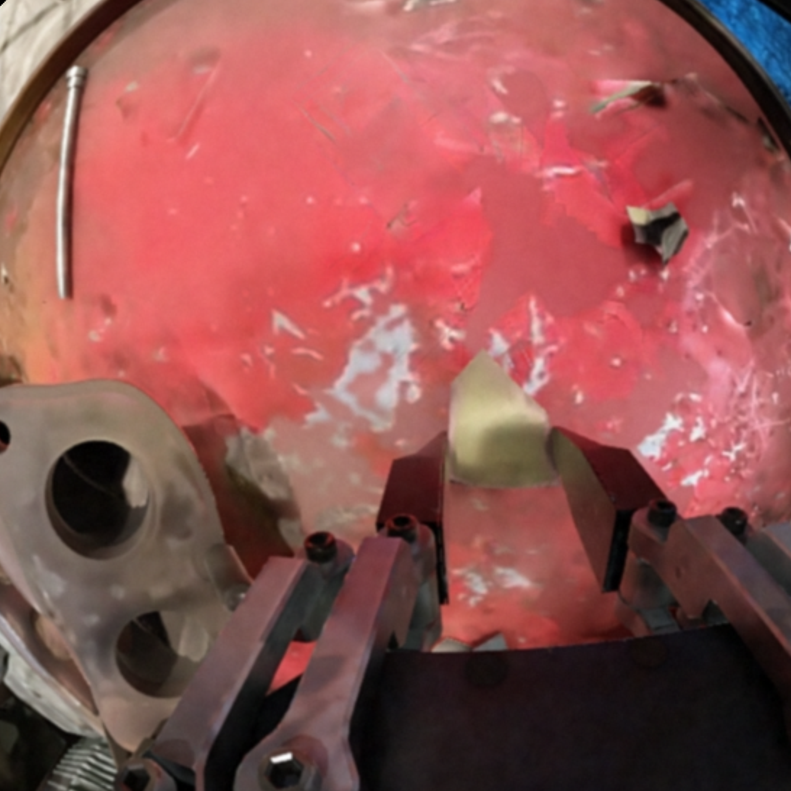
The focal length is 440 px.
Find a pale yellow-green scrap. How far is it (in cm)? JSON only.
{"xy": [506, 441], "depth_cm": 13.0}
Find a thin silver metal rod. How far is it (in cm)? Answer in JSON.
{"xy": [63, 223], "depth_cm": 12.8}
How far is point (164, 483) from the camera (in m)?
0.12
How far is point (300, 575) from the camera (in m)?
0.05
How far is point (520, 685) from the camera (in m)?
0.04
